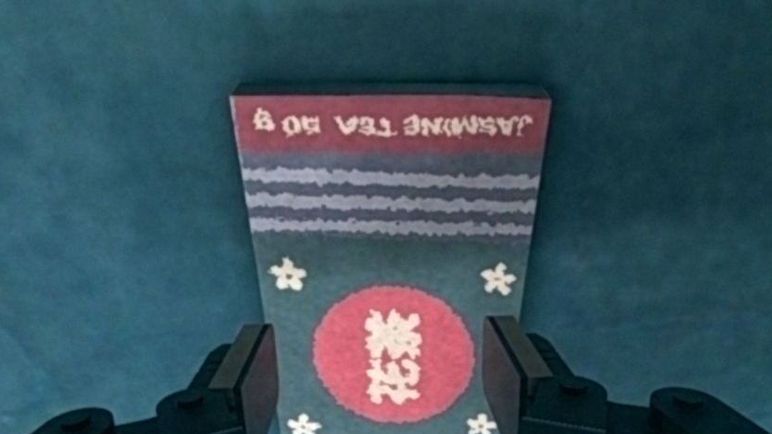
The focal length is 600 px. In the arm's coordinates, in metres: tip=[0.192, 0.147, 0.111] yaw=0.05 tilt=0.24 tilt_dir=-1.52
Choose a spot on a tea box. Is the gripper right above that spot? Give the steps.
Tea box: at (445, 247)
Where the gripper would land: (375, 247)
Error right in the image ≈ 0.023 m
Error up in the image ≈ -0.001 m
Image right, in the arm's axes = (cos(yaw), sin(yaw)) = (cos(0.05), sin(0.05)) = (0.999, 0.050)
Image up, in the arm's axes = (-sin(yaw), cos(yaw)) = (-0.050, 0.999)
Move = error right · image right + error up · image up = 0.023 · (0.999, 0.050) + (-0.001) · (-0.050, 0.999) = (0.023, 0.000) m
Target = tip + move = (0.192, 0.147) + (0.023, 0.000) = (0.215, 0.147) m
Length of the move = √(0.023² + 0.000²) = 0.023 m
Lined up (within 0.02 m)? 0.023 ≥ 0.02, so no
